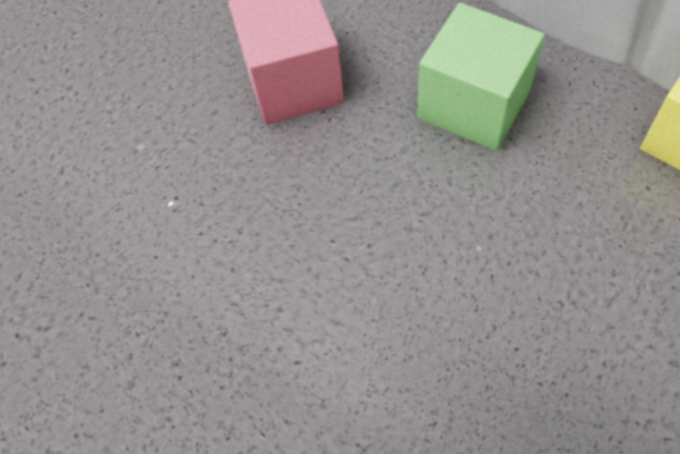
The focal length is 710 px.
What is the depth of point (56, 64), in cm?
47.0
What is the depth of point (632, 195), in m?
0.41
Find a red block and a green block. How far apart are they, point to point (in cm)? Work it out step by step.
Red block: pixel (312, 81), depth: about 42.1 cm
Green block: pixel (467, 84), depth: about 39.1 cm
Gap in the image plane: about 8.8 cm
Depth gap = 42.1 - 39.1 = 3.0 cm
Straight-line distance = sqrt(gap in the image plane^2 + depth gap^2) = sqrt(8.8^2 + 3.0^2) = 9.3 cm
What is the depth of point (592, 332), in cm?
37.0
